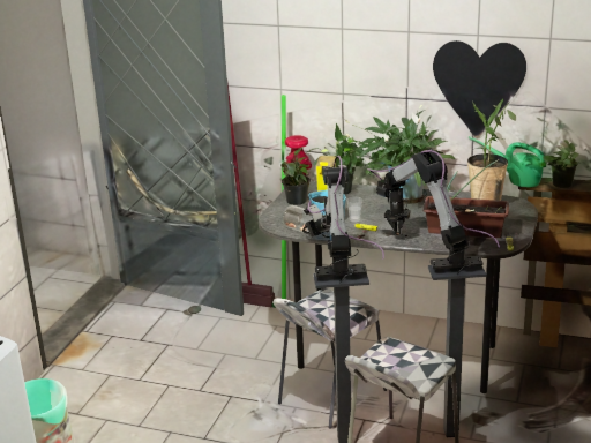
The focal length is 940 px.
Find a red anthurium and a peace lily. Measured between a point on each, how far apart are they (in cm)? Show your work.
Red anthurium: pixel (297, 185), depth ~ 436.3 cm
Peace lily: pixel (399, 144), depth ~ 424.3 cm
Gap in the image plane ~ 49.6 cm
Depth gap = 436.3 - 424.3 = 12.0 cm
Distance = sqrt(gap in the image plane**2 + depth gap**2) = sqrt(49.6**2 + 12.0**2) = 51.0 cm
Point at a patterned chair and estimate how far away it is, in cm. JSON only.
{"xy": [321, 314], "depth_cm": 407.1}
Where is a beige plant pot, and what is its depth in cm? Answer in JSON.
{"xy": [491, 188], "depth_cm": 417.6}
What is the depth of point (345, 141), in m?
4.405
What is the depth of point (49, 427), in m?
3.897
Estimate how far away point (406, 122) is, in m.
4.256
